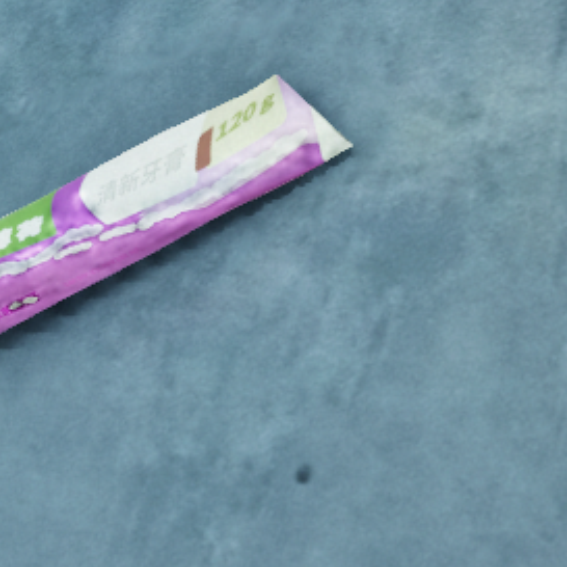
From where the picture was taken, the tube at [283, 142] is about 56.2 centimeters away.
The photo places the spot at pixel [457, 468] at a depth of 49.0 centimeters.
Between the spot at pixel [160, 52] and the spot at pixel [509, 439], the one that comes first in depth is the spot at pixel [509, 439].
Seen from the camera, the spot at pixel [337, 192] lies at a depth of 55.5 centimeters.
